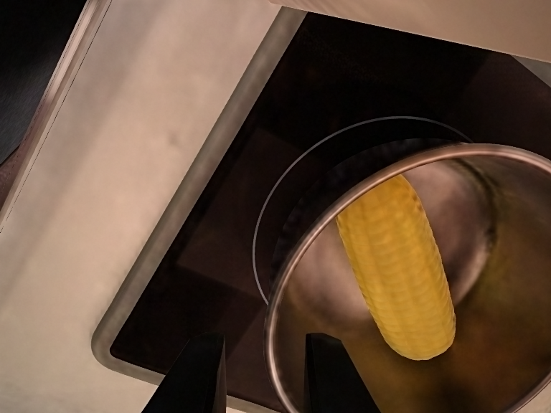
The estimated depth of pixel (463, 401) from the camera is 0.19 metres.
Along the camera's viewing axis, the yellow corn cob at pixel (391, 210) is 0.16 metres out.
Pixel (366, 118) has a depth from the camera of 0.18 metres.
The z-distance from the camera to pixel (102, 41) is 0.16 metres.
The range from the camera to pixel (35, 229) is 0.18 metres.
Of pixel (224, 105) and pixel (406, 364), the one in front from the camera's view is pixel (224, 105).
